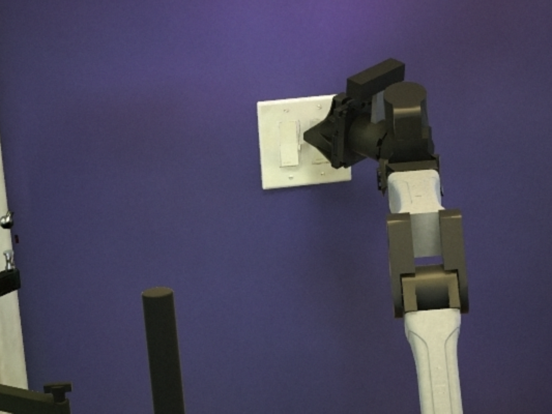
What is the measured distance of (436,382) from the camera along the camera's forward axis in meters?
2.642

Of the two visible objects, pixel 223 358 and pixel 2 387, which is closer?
pixel 2 387

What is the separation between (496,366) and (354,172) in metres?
0.367

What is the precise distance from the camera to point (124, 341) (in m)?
3.185

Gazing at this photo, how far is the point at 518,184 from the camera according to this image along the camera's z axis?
3.197m

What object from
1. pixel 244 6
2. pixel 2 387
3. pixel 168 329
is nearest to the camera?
pixel 168 329

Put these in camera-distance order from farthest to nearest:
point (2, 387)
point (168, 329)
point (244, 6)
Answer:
point (244, 6), point (2, 387), point (168, 329)

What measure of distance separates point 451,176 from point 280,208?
246 millimetres

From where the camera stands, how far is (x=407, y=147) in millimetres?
2935

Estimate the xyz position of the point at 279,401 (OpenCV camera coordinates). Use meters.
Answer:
(0.004, 0.279, 3.241)

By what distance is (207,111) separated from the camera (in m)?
3.108

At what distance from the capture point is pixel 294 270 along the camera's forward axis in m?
3.189

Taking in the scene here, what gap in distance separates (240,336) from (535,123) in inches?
20.28

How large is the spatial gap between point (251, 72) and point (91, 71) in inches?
8.61

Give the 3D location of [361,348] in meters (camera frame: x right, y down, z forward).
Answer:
(0.123, 0.203, 3.235)

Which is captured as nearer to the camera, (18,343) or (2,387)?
(2,387)

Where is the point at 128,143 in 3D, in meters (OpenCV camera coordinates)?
(-0.202, -0.088, 3.106)

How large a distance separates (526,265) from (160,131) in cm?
56.6

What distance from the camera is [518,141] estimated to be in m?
3.179

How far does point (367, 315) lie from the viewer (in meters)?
3.222

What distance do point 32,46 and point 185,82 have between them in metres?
0.215

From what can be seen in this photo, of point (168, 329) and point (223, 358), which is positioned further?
point (223, 358)

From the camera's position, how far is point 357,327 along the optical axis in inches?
126.99
